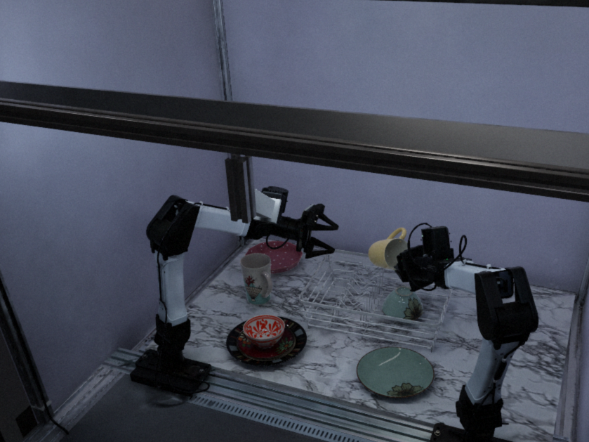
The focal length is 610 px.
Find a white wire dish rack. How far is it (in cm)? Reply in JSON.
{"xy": [307, 302], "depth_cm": 168.7}
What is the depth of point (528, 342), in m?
1.707
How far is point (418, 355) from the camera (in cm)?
163.3
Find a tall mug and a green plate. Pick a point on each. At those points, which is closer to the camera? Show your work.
Tall mug: at (257, 275), depth ≈ 182.0 cm
Green plate: at (398, 365), depth ≈ 162.9 cm
Compare the depths: 162.9 < 182.0
Closer: green plate
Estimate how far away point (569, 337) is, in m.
1.799
